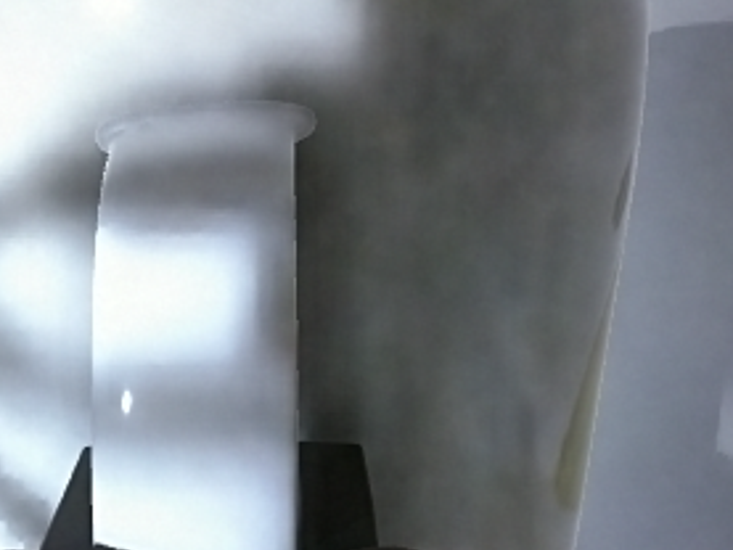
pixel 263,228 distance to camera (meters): 0.14
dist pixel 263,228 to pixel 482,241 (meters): 0.04
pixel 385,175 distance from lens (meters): 0.16
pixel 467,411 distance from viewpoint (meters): 0.18
